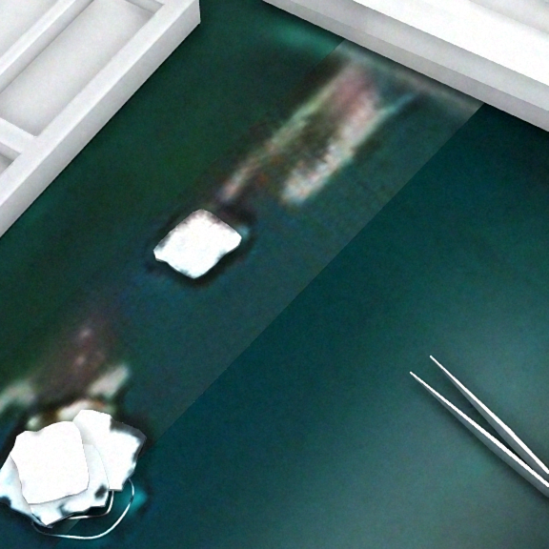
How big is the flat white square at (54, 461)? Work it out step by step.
Actual span ~ 3.2 cm
Endpoints: (18, 472), (84, 454)
Apparent span = sqrt((84 - 18)**2 + (472 - 454)**2) = 68 px
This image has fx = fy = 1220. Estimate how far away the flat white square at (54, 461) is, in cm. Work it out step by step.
Depth = focal length * actual span / apparent span = 1220 * 3.2 / 68 = 57.4 cm
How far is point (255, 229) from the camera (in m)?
0.643
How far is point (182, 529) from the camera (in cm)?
55.7
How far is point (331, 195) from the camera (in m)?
0.652
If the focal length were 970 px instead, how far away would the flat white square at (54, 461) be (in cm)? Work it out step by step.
Depth = focal length * actual span / apparent span = 970 * 3.2 / 68 = 45.6 cm
